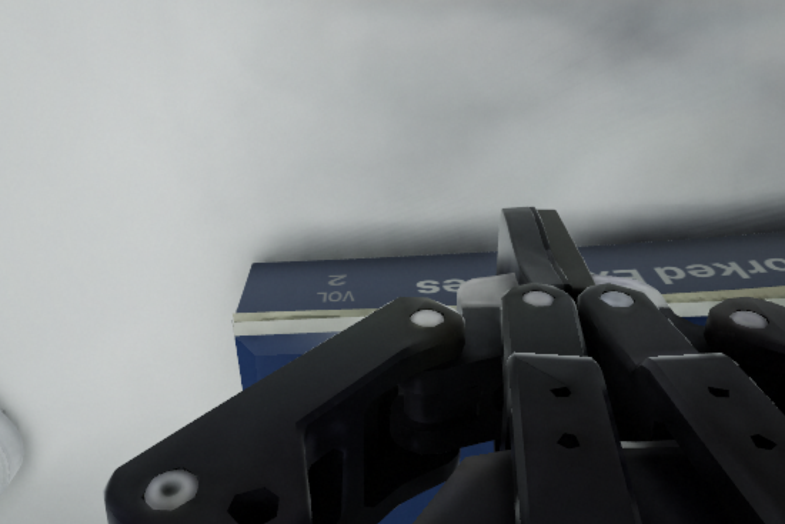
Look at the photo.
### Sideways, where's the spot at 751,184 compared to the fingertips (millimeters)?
92mm to the right, approximately.

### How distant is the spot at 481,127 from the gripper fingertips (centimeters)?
9.1cm in a straight line.

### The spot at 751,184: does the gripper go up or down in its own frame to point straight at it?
It's down in the gripper's frame.

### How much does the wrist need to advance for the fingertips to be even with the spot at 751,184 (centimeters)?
Around 9.0cm forward.

